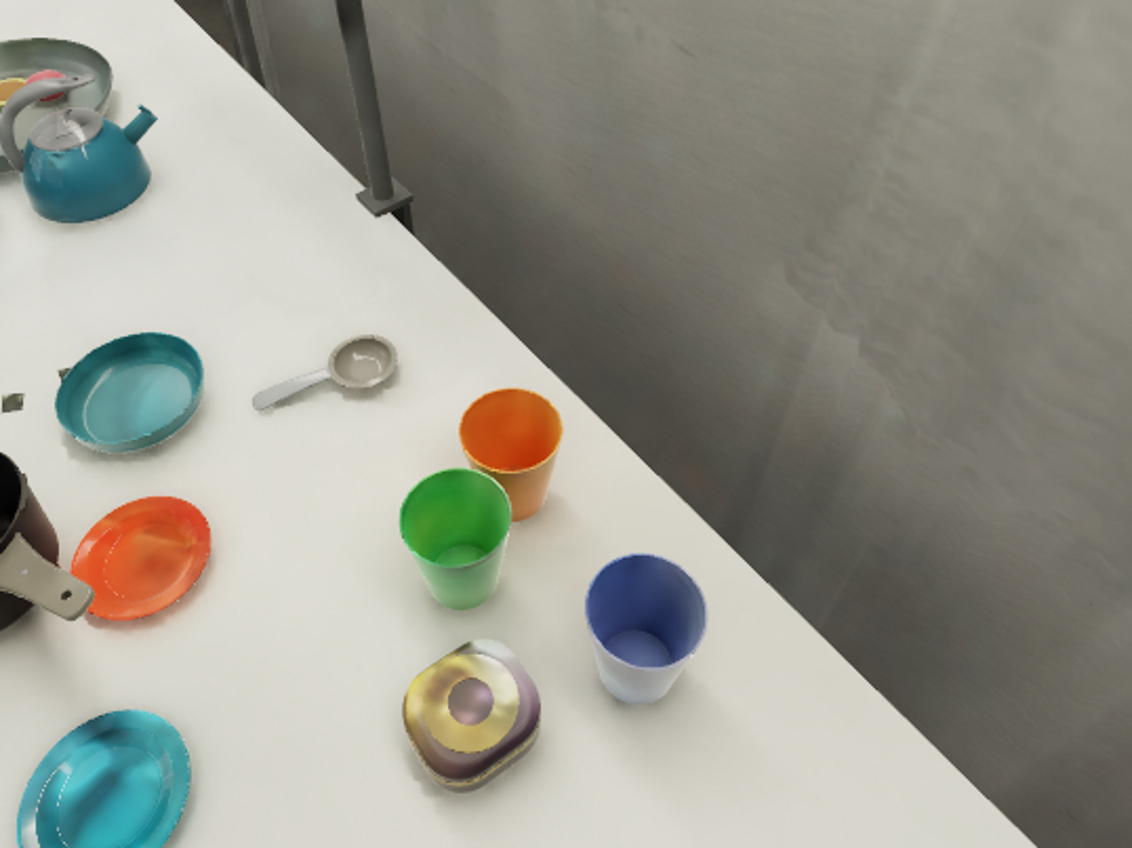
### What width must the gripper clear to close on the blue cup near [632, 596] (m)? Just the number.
0.07

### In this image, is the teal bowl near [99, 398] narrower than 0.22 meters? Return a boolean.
true

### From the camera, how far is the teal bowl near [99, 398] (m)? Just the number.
0.77

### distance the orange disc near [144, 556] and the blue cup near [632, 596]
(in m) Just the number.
0.35

